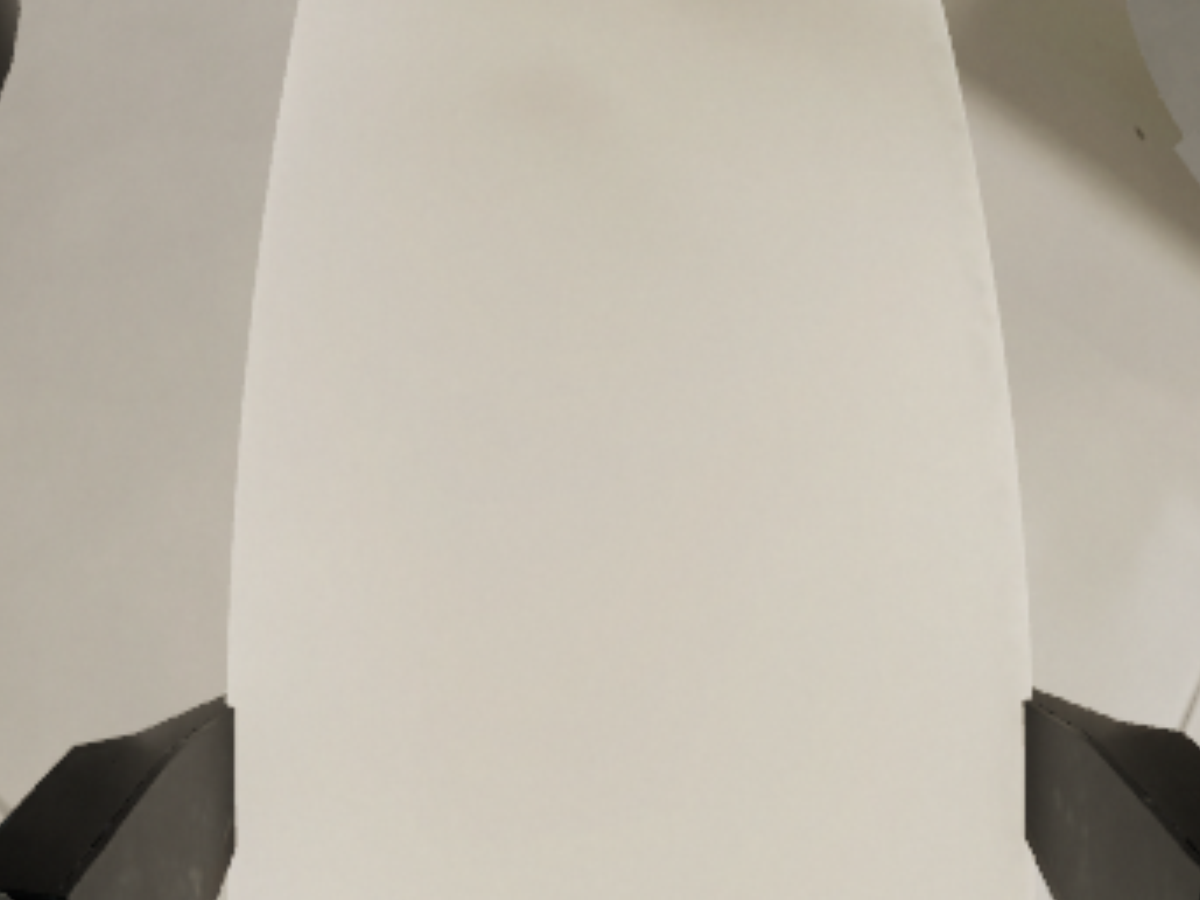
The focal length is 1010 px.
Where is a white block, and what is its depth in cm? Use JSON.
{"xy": [694, 754], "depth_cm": 11.1}
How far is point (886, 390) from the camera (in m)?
0.118
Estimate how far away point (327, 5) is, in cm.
12.8
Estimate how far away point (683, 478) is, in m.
0.116
